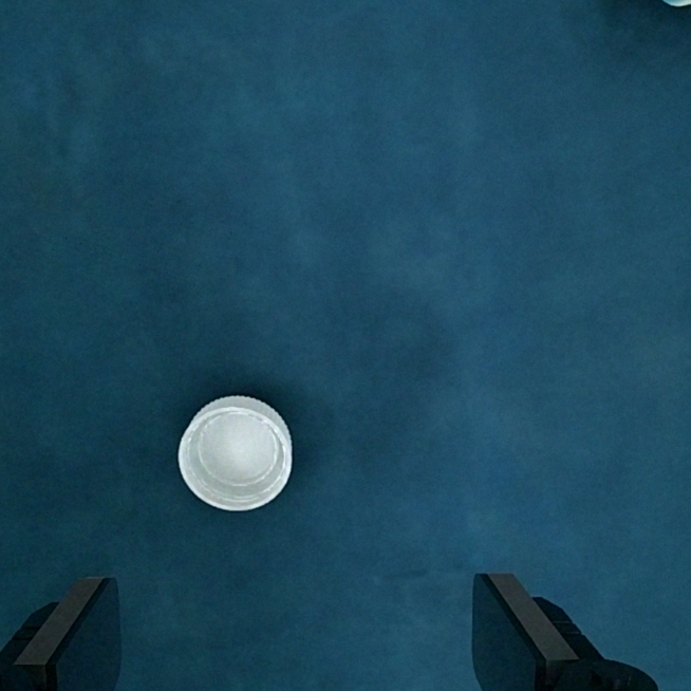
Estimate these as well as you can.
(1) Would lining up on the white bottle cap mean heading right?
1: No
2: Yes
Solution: 1
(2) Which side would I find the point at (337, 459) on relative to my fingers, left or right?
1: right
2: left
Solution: 1
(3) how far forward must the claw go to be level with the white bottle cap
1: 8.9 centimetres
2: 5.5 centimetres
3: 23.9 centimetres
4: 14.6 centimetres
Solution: 2
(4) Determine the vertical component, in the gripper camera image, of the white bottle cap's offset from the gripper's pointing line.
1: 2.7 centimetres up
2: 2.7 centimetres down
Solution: 1
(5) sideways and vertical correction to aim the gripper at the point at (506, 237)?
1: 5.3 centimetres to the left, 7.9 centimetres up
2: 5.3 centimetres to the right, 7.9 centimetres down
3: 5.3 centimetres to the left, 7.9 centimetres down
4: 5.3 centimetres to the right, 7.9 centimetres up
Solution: 4
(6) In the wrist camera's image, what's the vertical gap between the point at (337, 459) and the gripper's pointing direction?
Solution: 2.0 centimetres up
